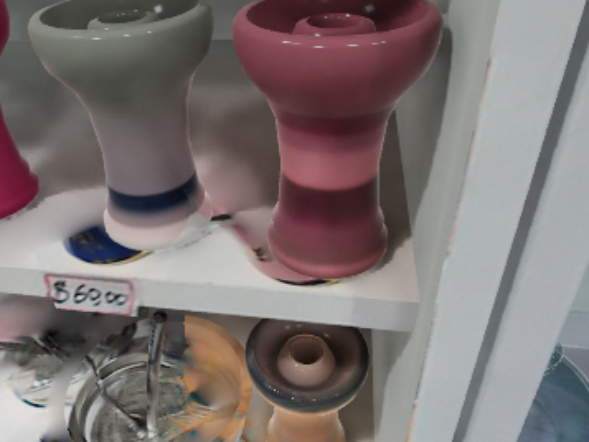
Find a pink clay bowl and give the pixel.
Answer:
[292, 51]

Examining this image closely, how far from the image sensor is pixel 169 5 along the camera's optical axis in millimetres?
175

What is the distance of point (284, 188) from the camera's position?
0.17m

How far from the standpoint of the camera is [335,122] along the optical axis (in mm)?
143

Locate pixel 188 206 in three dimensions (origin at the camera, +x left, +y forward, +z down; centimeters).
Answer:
(3.9, 18.8, -0.5)

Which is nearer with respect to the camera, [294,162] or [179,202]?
[294,162]

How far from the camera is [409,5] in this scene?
0.15 meters

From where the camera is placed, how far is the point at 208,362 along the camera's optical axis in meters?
0.33

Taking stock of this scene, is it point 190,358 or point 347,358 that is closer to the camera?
point 347,358

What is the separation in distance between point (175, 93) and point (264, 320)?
5.33 inches

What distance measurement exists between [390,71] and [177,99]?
0.235 ft

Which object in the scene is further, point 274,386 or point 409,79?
point 274,386

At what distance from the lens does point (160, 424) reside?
0.30 meters

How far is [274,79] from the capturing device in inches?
5.23

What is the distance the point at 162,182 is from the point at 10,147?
0.258ft

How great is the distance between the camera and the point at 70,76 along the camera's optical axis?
5.65 inches

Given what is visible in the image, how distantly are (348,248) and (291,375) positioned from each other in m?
0.10

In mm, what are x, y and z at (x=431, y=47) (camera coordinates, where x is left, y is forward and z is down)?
(-34, 134, -44)
